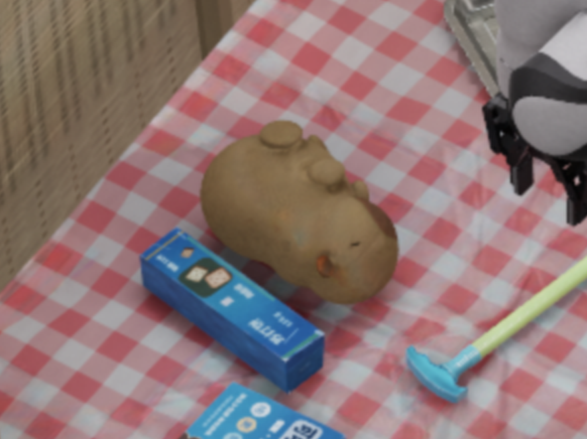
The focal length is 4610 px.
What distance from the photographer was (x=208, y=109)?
4742 millimetres

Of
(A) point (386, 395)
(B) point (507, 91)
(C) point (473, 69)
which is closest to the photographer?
(B) point (507, 91)

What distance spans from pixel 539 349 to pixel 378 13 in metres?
0.494

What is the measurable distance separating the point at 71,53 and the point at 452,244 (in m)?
0.692

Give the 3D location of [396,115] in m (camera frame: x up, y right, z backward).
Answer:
(0.106, 0.105, -4.723)

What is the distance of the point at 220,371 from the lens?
4.504 meters

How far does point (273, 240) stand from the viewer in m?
4.504

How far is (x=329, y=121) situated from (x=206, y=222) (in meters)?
0.183

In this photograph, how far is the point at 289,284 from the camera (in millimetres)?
4575

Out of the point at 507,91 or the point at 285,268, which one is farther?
the point at 285,268

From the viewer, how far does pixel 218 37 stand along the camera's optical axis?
5.399 metres

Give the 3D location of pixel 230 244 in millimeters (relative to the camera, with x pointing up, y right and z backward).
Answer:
(-25, -62, -4550)

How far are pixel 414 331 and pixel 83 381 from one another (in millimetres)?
328

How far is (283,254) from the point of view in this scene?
4500 mm

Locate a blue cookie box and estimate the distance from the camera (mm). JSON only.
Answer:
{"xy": [255, 321], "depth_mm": 4479}

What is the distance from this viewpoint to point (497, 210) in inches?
182.19

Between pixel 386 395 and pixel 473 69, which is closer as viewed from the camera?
pixel 386 395

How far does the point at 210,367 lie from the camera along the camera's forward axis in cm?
450.8

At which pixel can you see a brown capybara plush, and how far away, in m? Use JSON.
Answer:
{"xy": [291, 210], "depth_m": 4.495}
